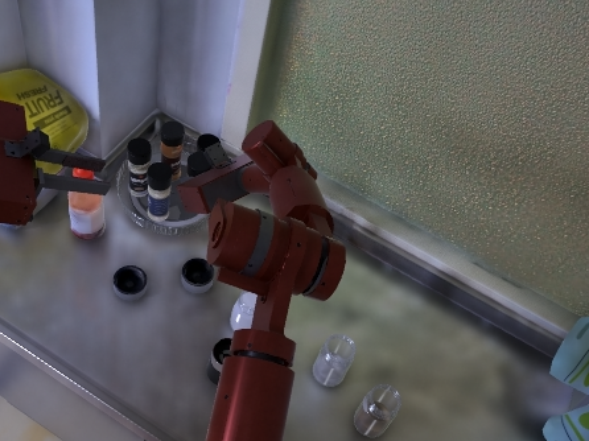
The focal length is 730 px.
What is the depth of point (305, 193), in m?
0.797
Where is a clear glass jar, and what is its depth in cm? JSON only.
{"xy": [337, 343], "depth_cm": 112.9}
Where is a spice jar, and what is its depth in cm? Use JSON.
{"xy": [163, 213], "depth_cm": 125.4}
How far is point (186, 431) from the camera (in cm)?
107.4
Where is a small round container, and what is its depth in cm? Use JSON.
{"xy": [200, 276], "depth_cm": 121.9}
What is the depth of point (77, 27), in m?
1.079
